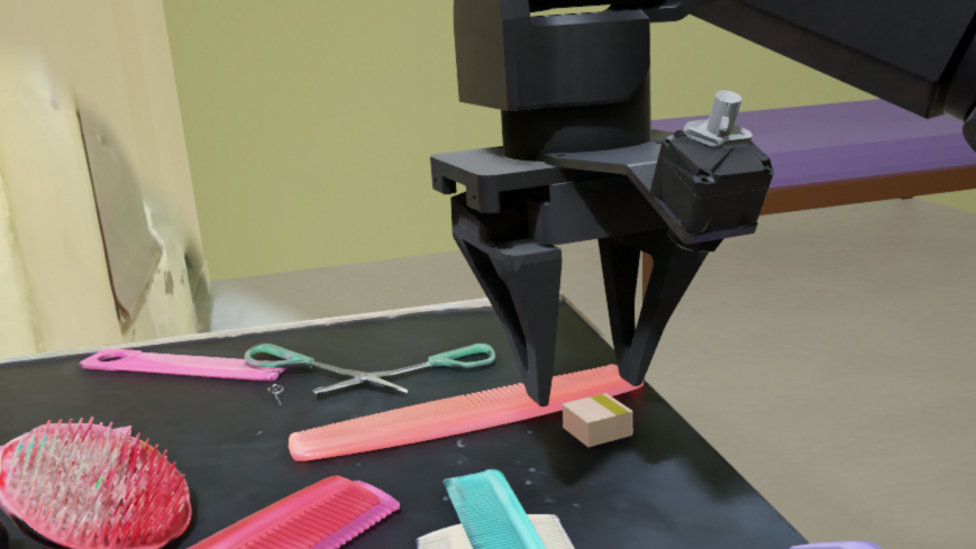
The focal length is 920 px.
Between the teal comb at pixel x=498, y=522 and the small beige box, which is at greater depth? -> The small beige box
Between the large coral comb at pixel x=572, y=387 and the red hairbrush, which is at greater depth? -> The large coral comb
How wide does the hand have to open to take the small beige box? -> 3.8 cm
